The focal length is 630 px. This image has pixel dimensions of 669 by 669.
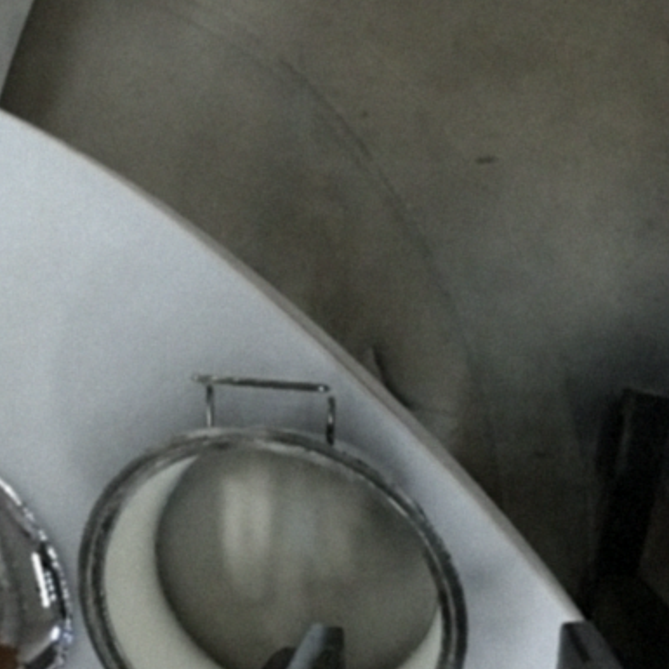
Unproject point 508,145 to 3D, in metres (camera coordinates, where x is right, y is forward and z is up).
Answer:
(0.254, 0.872, 0.278)

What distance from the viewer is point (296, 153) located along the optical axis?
92.1 cm

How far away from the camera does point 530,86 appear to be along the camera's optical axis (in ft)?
2.84

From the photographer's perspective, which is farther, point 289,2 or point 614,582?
point 289,2

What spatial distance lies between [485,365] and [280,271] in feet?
1.07

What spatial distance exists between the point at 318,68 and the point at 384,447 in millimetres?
863

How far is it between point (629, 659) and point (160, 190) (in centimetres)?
95.7

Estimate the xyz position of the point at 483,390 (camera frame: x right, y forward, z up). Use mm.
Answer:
(210, 875, -81)

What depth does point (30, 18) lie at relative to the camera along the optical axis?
101.1 centimetres

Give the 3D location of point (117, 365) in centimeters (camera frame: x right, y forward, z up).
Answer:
(-6.9, 19.2, -1.1)

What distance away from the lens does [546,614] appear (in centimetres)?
17.0

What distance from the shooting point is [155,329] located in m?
0.19

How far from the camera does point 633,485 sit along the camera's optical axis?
30.78 inches

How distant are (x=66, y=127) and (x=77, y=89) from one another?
0.231 feet

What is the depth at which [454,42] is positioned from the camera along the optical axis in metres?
0.89

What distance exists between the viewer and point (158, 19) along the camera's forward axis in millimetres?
965

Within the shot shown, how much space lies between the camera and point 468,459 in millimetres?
877

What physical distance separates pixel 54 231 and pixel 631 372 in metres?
0.83

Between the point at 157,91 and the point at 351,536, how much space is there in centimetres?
95.2
